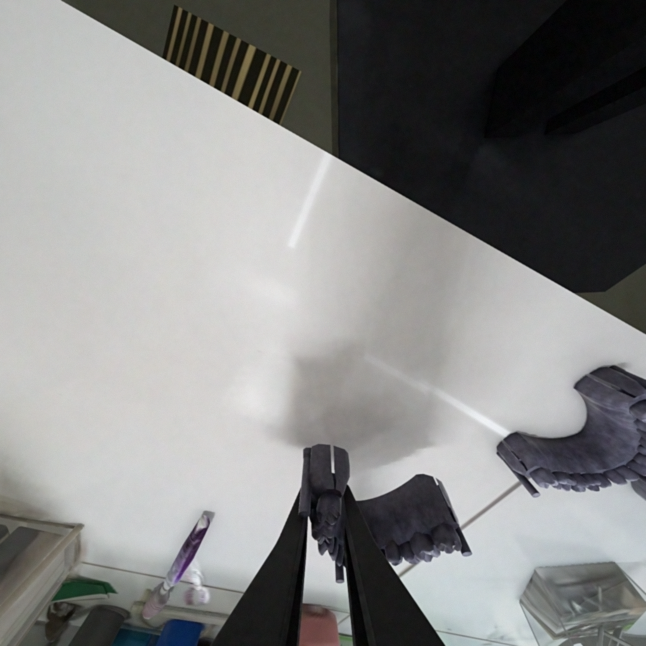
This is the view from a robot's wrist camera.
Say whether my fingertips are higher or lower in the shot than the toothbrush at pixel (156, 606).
Higher
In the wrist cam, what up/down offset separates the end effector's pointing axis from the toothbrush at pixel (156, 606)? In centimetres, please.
Down by 21.7 cm
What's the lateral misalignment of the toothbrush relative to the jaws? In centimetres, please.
Left by 17.0 cm
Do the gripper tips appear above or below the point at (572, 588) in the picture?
Above
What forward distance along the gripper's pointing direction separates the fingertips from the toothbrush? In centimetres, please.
Approximately 5.9 cm
